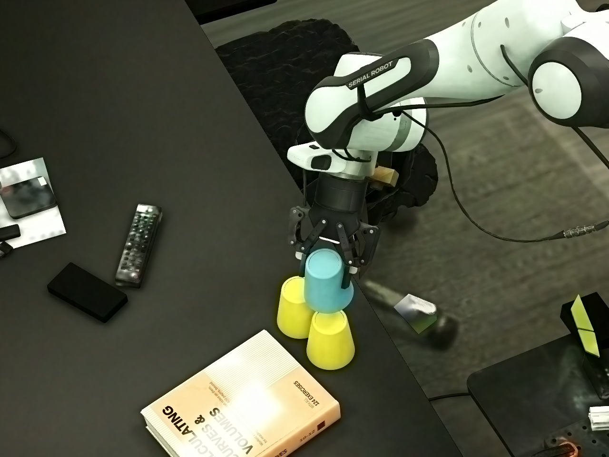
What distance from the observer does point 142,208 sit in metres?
2.29

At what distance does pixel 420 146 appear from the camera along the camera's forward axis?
2.66 m

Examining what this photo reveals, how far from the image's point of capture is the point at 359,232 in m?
2.54

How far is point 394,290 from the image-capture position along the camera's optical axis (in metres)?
3.11

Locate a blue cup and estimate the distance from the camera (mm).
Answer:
[333, 300], 1994 mm

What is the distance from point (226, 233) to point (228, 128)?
257mm

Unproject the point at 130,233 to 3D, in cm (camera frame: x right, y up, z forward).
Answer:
(-30.1, -0.9, 226.0)

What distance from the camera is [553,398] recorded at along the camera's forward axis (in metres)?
1.92

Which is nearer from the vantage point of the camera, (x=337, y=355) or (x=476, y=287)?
(x=337, y=355)

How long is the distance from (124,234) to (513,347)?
1088 millimetres

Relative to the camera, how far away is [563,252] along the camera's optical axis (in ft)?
10.38

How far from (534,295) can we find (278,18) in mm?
1191

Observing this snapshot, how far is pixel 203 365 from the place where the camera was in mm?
2103

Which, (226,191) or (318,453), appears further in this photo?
(226,191)

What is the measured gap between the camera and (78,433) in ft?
6.66

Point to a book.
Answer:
(250, 402)

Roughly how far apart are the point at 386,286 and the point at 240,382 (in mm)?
1129

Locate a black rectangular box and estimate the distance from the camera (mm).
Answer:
[98,296], 2178 mm

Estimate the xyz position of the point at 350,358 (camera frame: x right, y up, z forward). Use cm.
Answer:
(7.4, -20.7, 209.3)

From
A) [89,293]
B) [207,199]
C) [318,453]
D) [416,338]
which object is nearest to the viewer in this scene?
[318,453]
